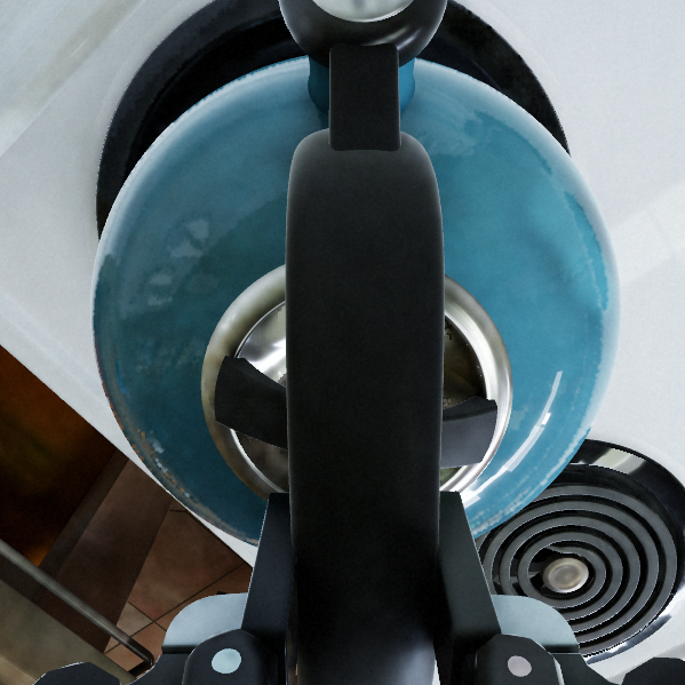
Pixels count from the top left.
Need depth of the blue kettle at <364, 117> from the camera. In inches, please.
4.9 inches
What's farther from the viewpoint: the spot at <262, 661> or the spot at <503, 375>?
the spot at <503, 375>
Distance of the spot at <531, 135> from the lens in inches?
7.2 inches
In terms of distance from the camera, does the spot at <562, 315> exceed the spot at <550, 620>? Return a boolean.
true
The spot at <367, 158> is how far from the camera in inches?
4.7 inches
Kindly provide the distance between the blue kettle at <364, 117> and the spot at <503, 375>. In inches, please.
3.4 inches
